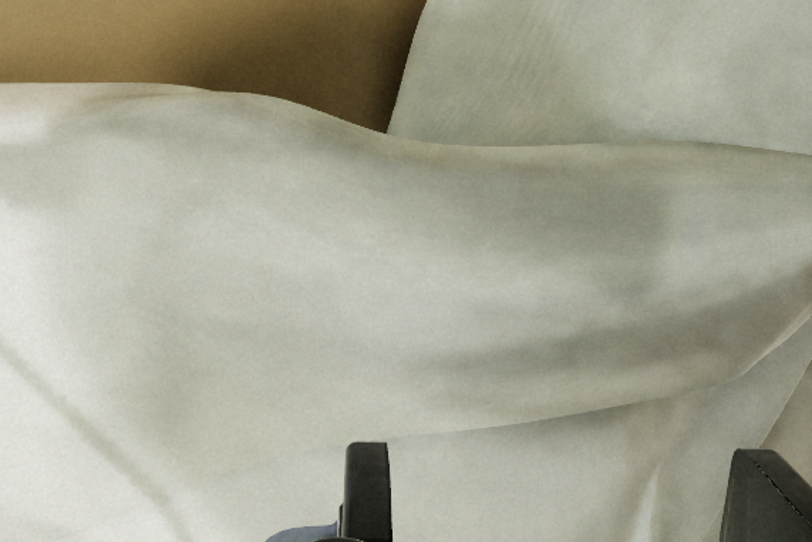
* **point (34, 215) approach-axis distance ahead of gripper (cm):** 1.8
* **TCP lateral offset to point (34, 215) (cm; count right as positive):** -9.5
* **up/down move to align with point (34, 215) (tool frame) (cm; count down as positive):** -4.4
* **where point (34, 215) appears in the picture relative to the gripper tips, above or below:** above
